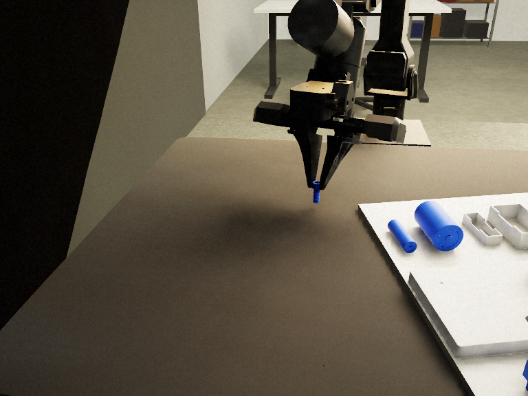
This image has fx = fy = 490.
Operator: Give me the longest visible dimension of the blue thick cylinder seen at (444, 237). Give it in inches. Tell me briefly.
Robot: close to 2.6 in
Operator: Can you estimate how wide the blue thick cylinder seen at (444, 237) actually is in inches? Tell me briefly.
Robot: roughly 1.3 in
